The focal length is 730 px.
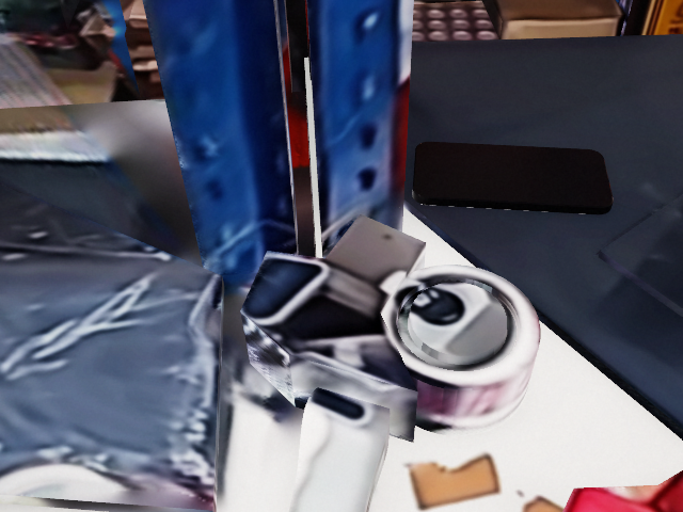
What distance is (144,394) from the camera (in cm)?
46.7

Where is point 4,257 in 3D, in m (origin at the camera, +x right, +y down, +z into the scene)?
(-0.259, 0.001, 0.559)

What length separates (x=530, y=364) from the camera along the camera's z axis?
43.3 centimetres

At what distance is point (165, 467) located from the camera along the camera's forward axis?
42.9 cm

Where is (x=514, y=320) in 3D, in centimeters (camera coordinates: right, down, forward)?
(10.9, 4.1, 45.8)

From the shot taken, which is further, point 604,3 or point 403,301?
point 604,3

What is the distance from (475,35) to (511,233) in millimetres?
1376

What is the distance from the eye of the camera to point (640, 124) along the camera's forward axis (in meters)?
0.668

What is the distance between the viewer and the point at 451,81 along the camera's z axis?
2.385ft

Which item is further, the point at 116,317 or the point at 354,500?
the point at 116,317

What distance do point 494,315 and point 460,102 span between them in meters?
0.310

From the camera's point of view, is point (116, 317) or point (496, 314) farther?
point (116, 317)

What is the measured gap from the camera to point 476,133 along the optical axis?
0.663m

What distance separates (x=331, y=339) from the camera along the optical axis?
1.440 feet

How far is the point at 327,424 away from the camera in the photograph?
0.426 meters

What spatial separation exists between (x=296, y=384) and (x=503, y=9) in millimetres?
1630

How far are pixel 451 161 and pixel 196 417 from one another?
0.307 meters
